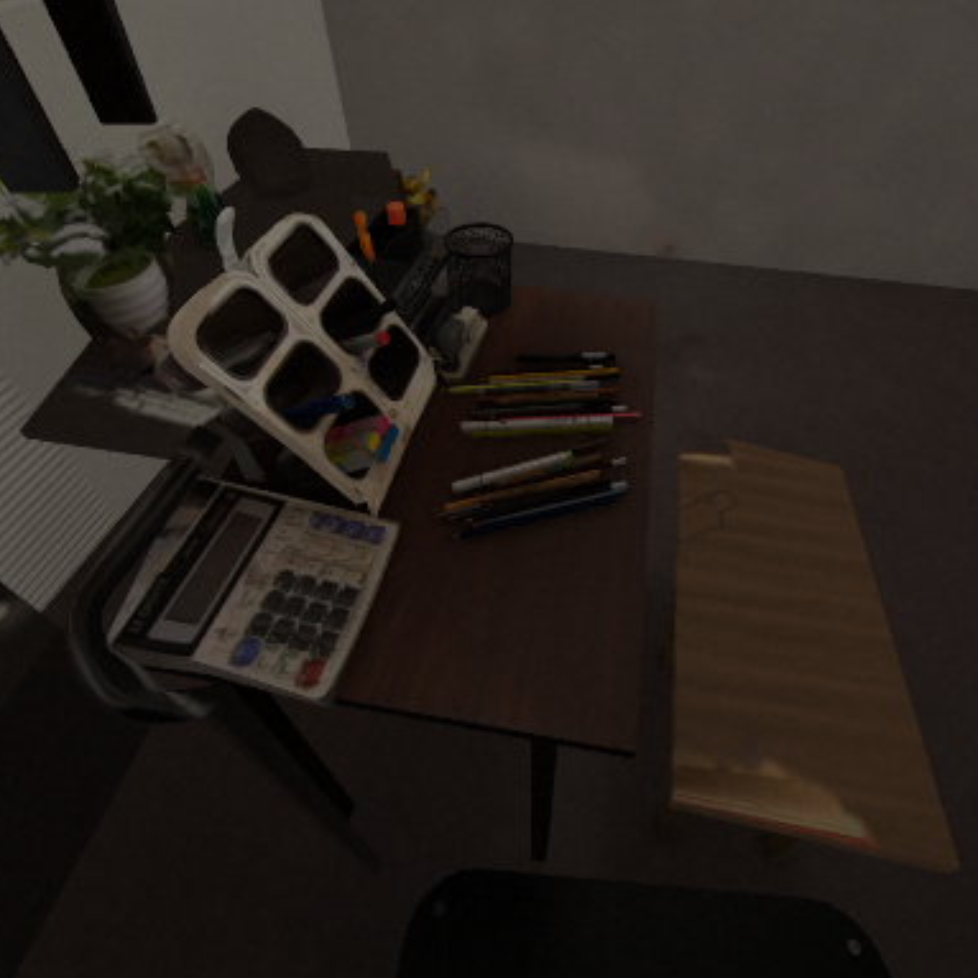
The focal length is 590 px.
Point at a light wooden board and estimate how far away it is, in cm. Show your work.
Position in the image: (754, 578)
Opposite edges: (806, 847), (818, 462)
Size in pixels = √((818 − 806)² + (847 − 462)²) = 385 px
Real size ≈ 54.1 cm
Distance from the camera = focal length × real size / size in pixels = 590 × 54.1 / 385 = 82.9 cm
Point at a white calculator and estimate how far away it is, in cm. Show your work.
Position in the image: (241, 563)
Opposite edges: (143, 563), (367, 615)
Size in pixels = √((367 − 143)² + (615 − 563)²) = 230 px
Real size ≈ 18.3 cm
Distance from the camera = focal length × real size / size in pixels = 590 × 18.3 / 230 = 46.9 cm
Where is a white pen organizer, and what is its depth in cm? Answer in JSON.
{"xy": [259, 289], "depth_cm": 50.4}
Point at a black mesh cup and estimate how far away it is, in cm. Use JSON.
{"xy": [481, 300], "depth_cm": 82.9}
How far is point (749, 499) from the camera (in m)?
0.928
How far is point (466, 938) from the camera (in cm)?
59.7
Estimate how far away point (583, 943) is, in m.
0.597
